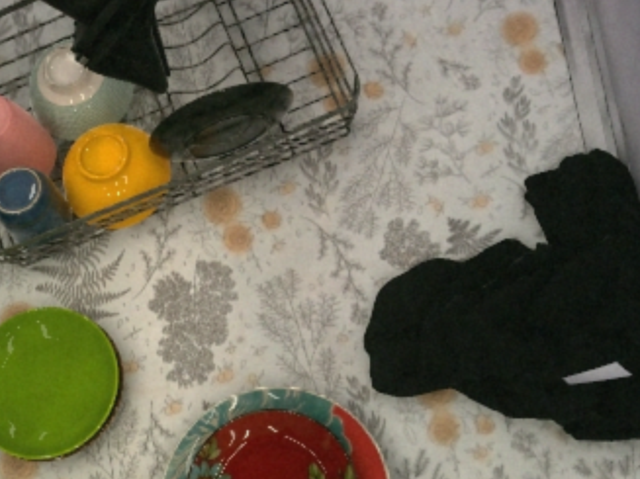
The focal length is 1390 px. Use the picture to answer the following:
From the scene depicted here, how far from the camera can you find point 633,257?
123.5cm

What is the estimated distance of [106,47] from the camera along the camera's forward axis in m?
1.20

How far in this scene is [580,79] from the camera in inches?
56.14

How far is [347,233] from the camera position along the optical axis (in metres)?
1.38

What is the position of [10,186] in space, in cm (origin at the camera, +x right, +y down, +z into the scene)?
(-30.0, -5.1, 133.3)

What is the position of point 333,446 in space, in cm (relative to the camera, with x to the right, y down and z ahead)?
(1.3, 19.1, 128.0)

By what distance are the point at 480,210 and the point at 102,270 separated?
0.39 m

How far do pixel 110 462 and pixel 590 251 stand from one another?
49.6 cm

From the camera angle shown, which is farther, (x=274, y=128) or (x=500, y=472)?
(x=274, y=128)

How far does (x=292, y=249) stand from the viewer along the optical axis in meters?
1.39

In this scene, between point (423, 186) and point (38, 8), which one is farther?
point (38, 8)

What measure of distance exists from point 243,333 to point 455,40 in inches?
14.87

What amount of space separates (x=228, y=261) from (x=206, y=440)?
0.19m

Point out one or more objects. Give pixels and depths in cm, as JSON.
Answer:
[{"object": "black plate", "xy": [239, 112], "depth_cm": 131.2}, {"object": "lime green plate", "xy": [26, 411], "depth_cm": 134.7}, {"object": "large red teal plate", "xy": [325, 409], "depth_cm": 129.8}, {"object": "black cloth", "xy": [599, 309], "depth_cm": 124.8}, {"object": "dish rack", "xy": [4, 251], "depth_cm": 129.8}]

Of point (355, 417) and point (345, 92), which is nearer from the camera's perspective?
point (355, 417)

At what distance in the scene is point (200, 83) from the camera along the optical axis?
4.805 feet

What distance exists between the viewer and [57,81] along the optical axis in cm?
139.6

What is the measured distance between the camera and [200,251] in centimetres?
139.7
